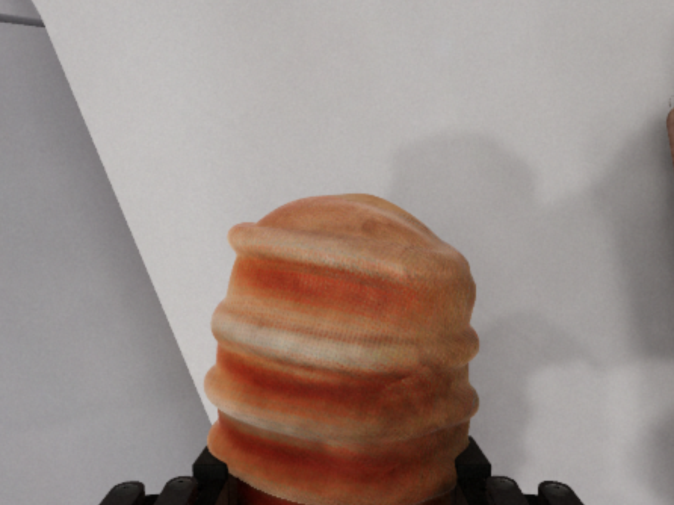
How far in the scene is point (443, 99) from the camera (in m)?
0.186

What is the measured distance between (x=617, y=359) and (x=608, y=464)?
3.8cm

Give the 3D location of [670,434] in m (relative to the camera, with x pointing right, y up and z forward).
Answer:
(0.104, -0.057, 0.163)

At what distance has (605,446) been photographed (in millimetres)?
175

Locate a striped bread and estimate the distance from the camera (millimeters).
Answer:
(392,354), 99 millimeters

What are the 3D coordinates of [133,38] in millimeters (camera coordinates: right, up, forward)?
(-94, 98, 270)

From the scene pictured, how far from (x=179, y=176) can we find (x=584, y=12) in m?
0.186

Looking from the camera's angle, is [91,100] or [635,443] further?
[91,100]

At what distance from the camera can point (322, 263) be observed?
0.101 meters

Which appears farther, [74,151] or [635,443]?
[74,151]

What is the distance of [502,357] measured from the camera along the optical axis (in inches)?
7.51

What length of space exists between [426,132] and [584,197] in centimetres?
5.6

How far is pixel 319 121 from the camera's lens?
217mm

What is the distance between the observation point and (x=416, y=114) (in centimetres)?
19.3

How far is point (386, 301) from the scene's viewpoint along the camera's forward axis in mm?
101

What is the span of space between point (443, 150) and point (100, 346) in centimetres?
21.6

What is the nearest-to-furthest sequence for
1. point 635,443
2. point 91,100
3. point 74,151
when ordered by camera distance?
point 635,443 → point 91,100 → point 74,151

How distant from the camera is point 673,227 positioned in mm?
154
